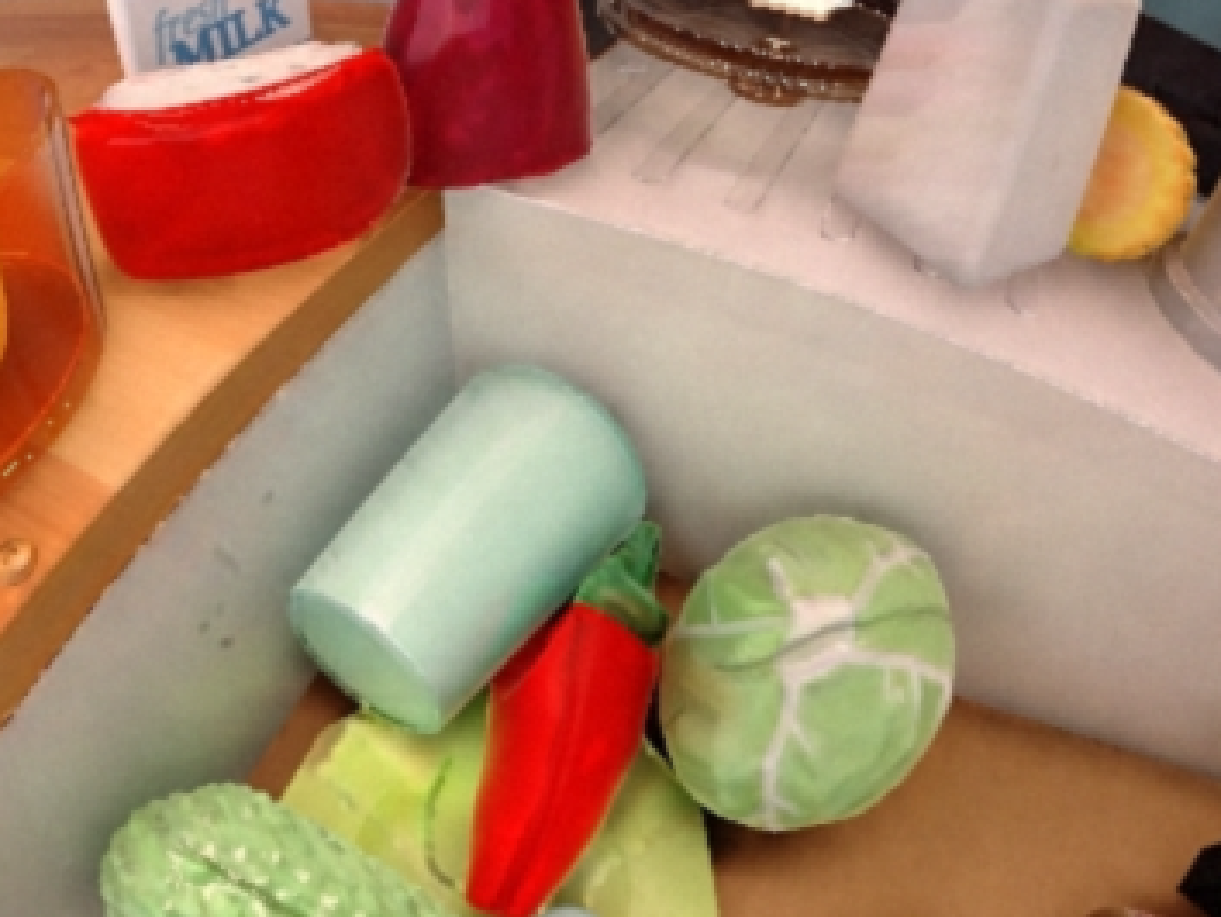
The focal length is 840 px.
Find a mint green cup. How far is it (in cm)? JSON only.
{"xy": [422, 563], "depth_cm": 14.3}
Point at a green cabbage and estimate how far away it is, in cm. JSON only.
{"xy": [850, 667], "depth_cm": 13.6}
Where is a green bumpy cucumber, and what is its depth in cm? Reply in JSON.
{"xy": [174, 887], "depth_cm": 10.7}
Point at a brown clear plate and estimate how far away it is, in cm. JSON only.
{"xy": [660, 5], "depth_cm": 16.9}
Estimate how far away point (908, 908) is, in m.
0.17
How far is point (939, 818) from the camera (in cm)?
17.8
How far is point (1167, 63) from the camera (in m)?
0.16
